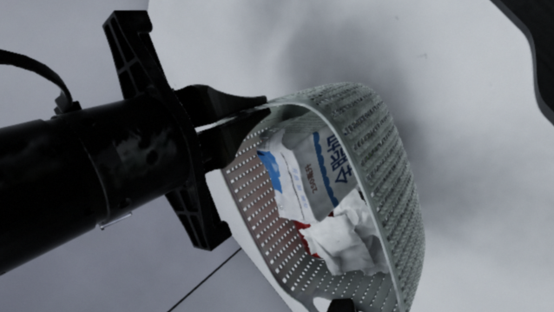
Operator: Estimate, in the real 3D scene, the distance from the white tissue @ (350, 254) to the spot at pixel (87, 104).
1) 116.4 centimetres
2) 26.0 centimetres
3) 246.4 centimetres
4) 55.0 centimetres
Robot: 4
Operator: How far into the scene is the white tissue @ (350, 254), counting from the camera?
1) 85.0 centimetres
2) 59.5 centimetres
3) 29.1 centimetres
4) 41.6 centimetres
Robot: 3
Operator: What distance separates the spot at pixel (269, 71) from the camera?
1) 69.8 centimetres
2) 37.7 centimetres
Robot: 2
Operator: Next, the distance between the basket @ (406, 268) and the spot at pixel (269, 71).
1) 26.8 centimetres
2) 52.8 centimetres
3) 104.2 centimetres
4) 205.7 centimetres
Robot: 1
